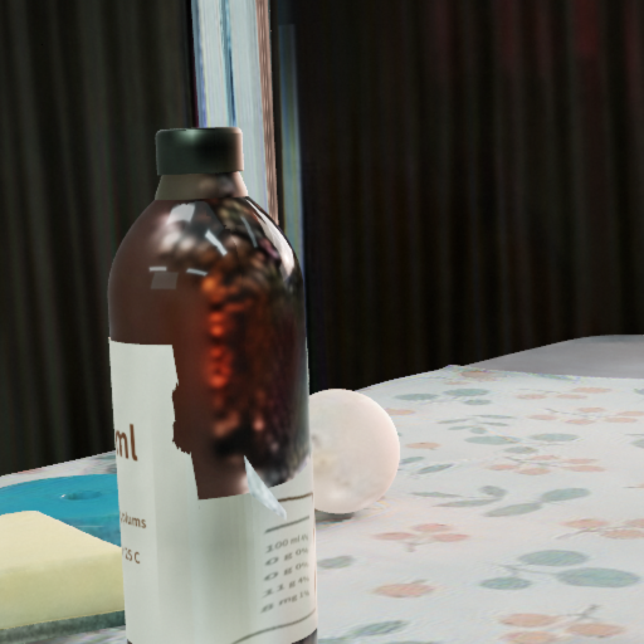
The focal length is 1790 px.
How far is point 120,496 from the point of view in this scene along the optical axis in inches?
23.01

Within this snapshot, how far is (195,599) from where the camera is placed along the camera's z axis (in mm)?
565

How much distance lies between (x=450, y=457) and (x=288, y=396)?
477 mm

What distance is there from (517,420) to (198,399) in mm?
623

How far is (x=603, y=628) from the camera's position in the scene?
671 mm

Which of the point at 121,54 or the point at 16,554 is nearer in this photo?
the point at 16,554

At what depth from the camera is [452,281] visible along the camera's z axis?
166.0 centimetres

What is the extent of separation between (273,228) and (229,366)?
5.0cm

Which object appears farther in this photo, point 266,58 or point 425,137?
point 425,137

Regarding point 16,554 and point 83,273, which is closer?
point 16,554

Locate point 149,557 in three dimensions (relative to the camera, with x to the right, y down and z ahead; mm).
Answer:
(-55, 75, 571)

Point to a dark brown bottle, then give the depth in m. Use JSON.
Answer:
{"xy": [175, 281], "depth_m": 0.556}

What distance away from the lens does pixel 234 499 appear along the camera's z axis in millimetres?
562

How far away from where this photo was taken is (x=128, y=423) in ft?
1.87

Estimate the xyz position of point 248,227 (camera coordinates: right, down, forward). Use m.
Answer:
(-0.023, -0.030, 0.567)

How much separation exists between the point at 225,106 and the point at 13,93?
166 mm

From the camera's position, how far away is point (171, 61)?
4.192 ft

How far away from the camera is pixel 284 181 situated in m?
1.73
